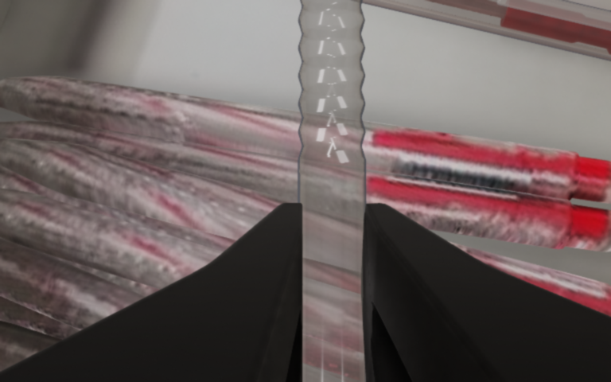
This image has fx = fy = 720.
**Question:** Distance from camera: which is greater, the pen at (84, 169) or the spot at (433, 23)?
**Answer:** the spot at (433, 23)

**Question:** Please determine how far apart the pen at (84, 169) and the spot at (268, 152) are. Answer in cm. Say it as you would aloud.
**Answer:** three centimetres

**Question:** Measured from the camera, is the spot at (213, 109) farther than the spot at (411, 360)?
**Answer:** yes

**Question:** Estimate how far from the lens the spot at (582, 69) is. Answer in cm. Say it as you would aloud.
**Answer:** fifteen centimetres

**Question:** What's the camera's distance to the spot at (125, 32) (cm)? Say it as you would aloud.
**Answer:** fifteen centimetres

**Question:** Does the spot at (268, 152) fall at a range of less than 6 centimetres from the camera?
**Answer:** no

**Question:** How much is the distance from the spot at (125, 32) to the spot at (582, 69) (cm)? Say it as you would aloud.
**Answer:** ten centimetres

